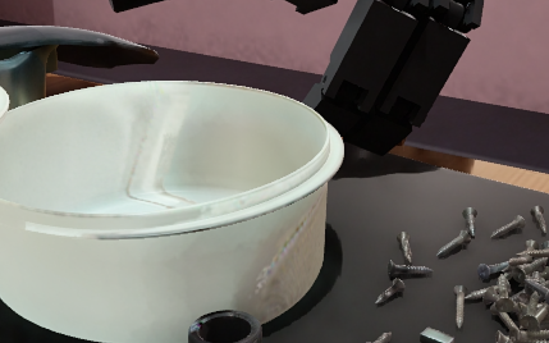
<question>Give me the depth of the white bowl at (239, 225).
A: 26.1 centimetres
B: 12.5 centimetres</question>
<answer>A</answer>
<question>Give me the depth of the spot at (236, 333).
A: 16.0 centimetres
B: 5.7 centimetres
C: 26.9 centimetres
D: 9.6 centimetres</question>
<answer>C</answer>
<question>Give me the depth of the spot at (76, 279).
A: 26.3 centimetres
B: 17.0 centimetres</question>
<answer>A</answer>
